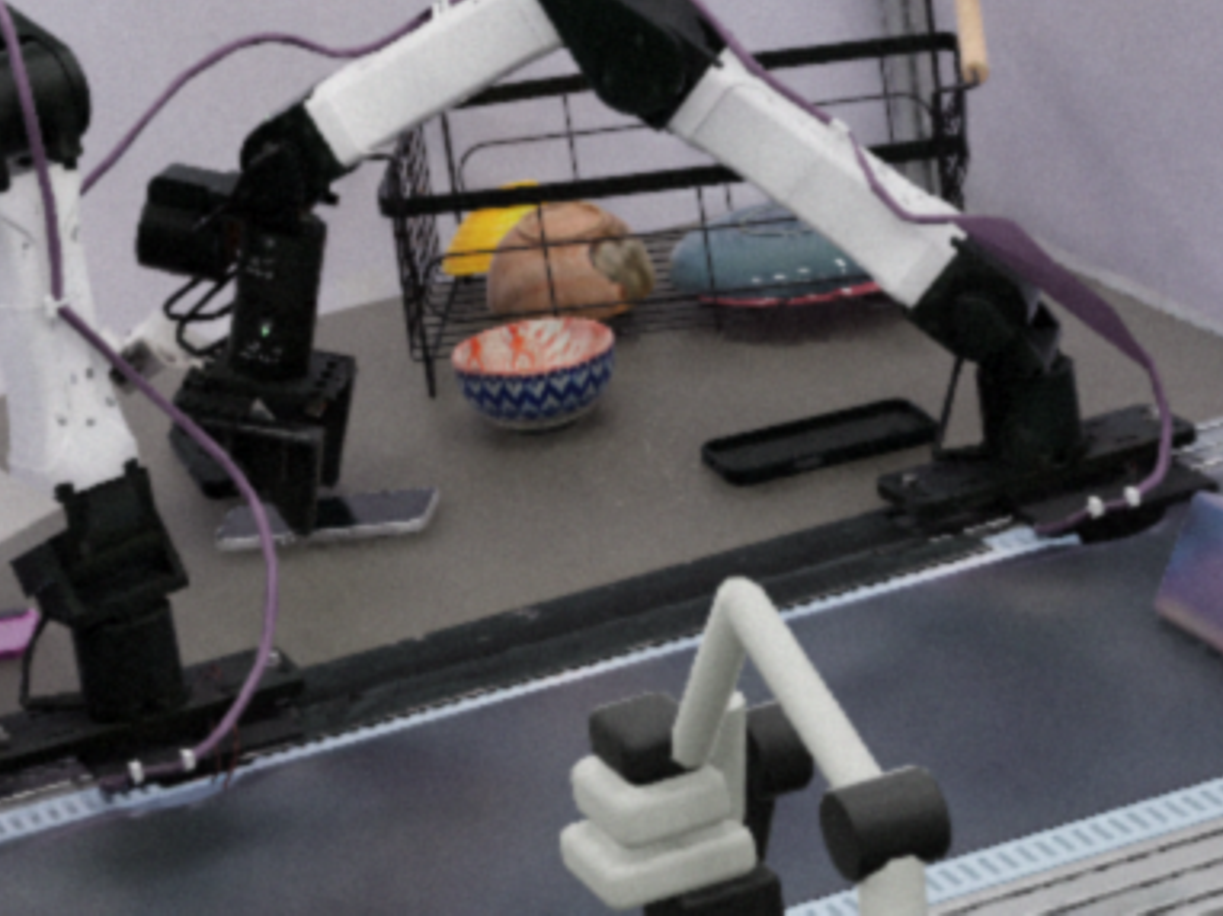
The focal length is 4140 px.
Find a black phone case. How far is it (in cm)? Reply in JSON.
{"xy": [837, 443], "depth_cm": 280.0}
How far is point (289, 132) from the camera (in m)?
2.703
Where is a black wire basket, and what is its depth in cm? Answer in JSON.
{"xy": [401, 206], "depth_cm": 298.4}
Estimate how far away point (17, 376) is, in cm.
244.7
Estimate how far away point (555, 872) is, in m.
2.232
